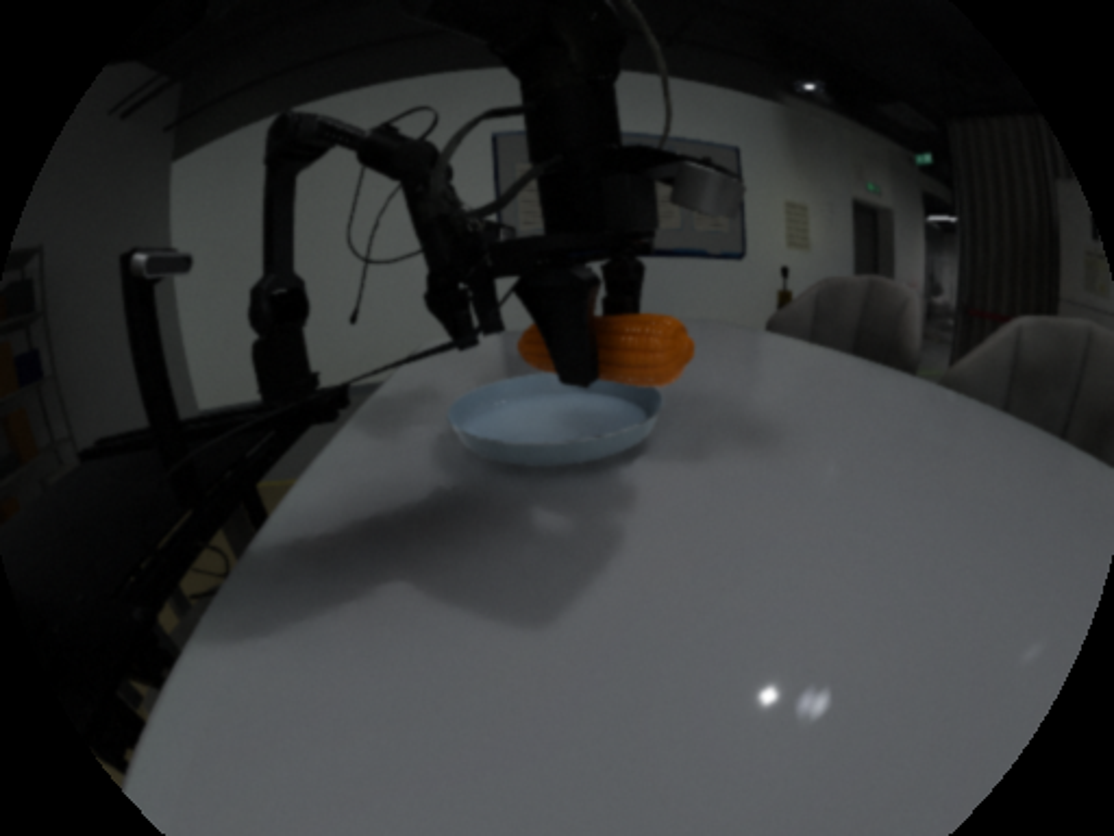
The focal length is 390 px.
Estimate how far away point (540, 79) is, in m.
0.162
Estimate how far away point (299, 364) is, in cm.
53.2
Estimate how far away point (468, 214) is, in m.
0.157
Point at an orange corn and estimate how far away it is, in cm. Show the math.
Pixel: (669, 345)
Edges: (598, 350), (694, 350)
Size in pixels = 694 − 598 = 96 px
Actual size ≈ 5.6 cm
Distance from the camera = focal length × actual size / size in pixels = 390 × 5.6 / 96 = 22.8 cm
